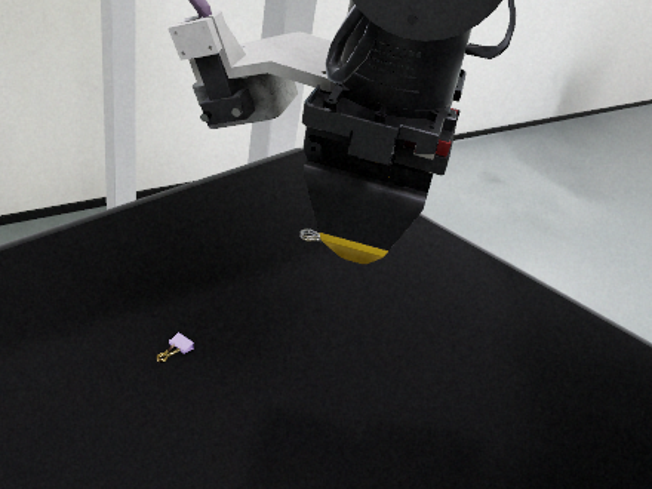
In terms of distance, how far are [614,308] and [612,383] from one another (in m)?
1.064

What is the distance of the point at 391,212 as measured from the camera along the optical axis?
0.319 m

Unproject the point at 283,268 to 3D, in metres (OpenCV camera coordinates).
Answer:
(-0.035, 0.022, 0.602)

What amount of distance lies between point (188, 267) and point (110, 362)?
125 millimetres

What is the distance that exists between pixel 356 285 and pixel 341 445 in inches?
7.14

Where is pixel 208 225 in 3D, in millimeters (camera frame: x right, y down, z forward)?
(-107, -17, 639)

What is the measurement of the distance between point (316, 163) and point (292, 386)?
217 millimetres

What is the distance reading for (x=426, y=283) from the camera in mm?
617

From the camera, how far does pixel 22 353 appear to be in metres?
0.475

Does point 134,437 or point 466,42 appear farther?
point 134,437

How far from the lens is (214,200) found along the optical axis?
678mm

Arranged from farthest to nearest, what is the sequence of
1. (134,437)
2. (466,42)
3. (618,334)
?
1. (618,334)
2. (134,437)
3. (466,42)

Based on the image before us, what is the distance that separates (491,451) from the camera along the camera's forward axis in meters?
0.460

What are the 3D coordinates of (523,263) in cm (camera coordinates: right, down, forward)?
(49.2, 4.6, 161.1)

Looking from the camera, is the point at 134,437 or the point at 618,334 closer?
the point at 134,437

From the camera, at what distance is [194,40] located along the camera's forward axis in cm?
30.8

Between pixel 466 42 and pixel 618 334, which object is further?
pixel 618 334

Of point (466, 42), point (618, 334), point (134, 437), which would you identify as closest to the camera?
point (466, 42)

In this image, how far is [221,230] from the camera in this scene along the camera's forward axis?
63.7 centimetres

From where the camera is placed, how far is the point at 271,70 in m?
0.312

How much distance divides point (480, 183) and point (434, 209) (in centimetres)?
25.7

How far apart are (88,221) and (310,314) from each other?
0.723 ft

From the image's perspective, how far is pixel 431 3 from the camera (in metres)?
0.208
